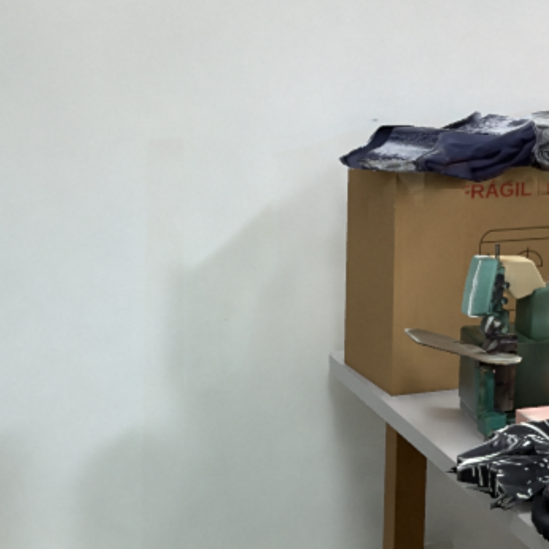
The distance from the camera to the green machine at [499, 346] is 2.24 m.
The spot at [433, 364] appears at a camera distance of 2.45 m.
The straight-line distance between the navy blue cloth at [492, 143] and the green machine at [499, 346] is 0.34 m.
